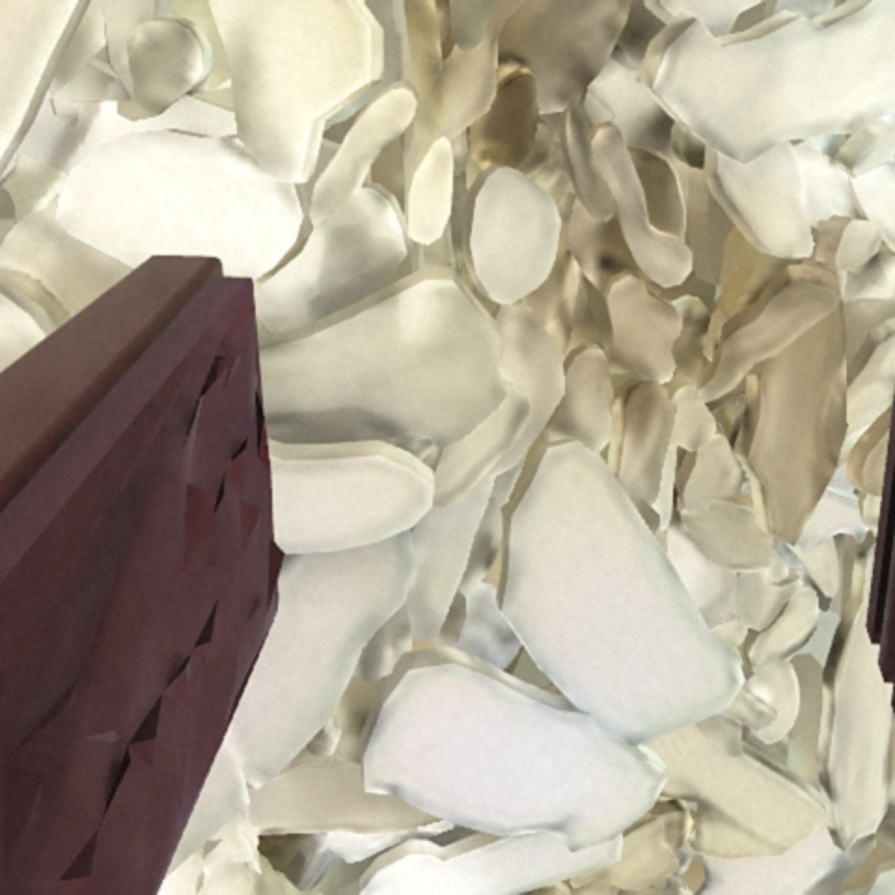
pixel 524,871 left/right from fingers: Left 0.4 inches
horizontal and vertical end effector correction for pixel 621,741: Right 0.1 inches and down 2.6 inches
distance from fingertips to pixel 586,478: 3.0 inches
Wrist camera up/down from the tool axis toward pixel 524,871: Down
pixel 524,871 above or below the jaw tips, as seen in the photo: Below
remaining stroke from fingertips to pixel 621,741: 2.4 inches
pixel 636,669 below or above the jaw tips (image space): Below
